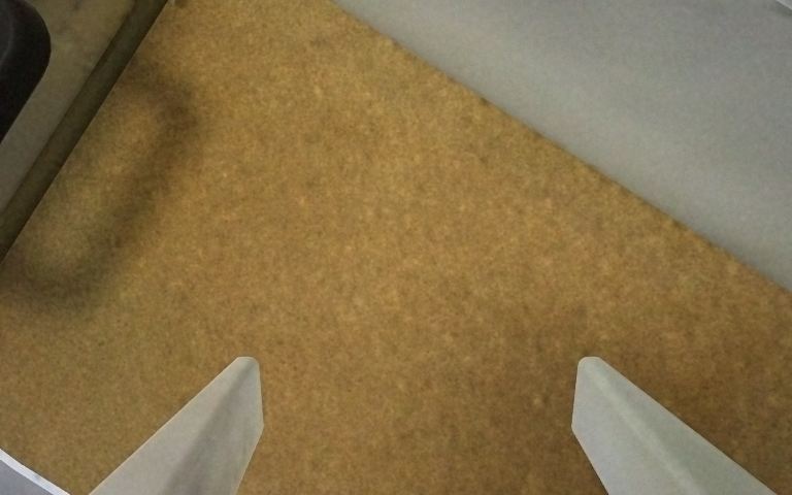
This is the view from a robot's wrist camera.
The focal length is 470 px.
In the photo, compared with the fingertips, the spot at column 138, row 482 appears lower.
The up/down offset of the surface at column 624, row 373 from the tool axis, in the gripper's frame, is 13.7 centimeters down.
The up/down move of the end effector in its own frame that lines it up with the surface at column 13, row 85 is 8.0 centimeters up.
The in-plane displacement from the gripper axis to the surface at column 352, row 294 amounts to 4.2 centimeters left and 8.0 centimeters down.
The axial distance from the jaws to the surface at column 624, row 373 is 25.4 centimeters.
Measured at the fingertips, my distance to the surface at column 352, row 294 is 29.9 centimeters.
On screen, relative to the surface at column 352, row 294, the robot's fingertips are lower.
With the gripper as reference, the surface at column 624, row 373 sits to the right.
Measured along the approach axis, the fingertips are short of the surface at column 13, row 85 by 18.8 centimeters.
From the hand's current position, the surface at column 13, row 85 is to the left.
